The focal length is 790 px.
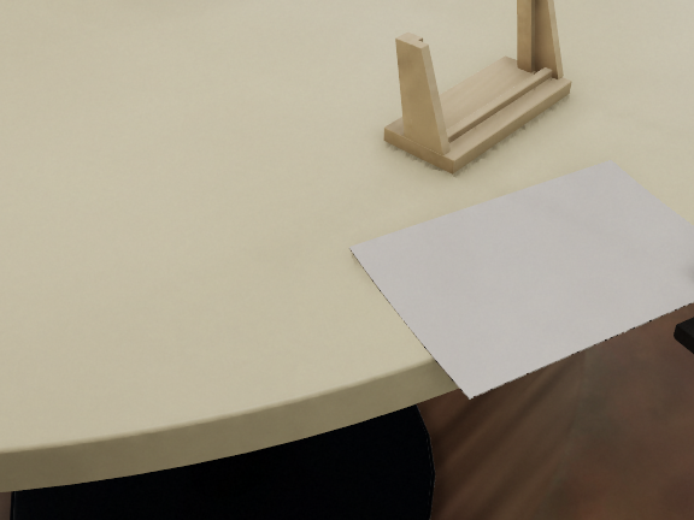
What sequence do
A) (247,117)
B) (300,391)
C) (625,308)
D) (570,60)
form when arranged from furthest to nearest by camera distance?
1. (570,60)
2. (247,117)
3. (625,308)
4. (300,391)

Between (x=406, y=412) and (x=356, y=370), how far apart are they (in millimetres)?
924

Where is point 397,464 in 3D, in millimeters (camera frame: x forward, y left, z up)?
(1113, -70, -287)

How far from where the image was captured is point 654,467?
3.715 feet

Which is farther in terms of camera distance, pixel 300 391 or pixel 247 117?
pixel 247 117

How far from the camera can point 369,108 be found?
0.418 meters

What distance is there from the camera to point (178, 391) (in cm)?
27.5

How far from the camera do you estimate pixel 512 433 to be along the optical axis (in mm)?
1178

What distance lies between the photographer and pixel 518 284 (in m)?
0.314

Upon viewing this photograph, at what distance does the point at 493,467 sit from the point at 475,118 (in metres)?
0.846

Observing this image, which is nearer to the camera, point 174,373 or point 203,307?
point 174,373

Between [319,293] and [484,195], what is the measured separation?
0.097 metres

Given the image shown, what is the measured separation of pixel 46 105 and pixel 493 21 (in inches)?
10.71

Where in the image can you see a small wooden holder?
(500, 101)

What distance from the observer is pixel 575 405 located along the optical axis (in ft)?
3.995

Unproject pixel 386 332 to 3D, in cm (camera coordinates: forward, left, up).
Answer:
(29.5, -1.5, -2.7)

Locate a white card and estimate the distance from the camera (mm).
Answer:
(498, 259), 325 mm

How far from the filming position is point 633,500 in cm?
109.3

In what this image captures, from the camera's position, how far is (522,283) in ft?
1.032
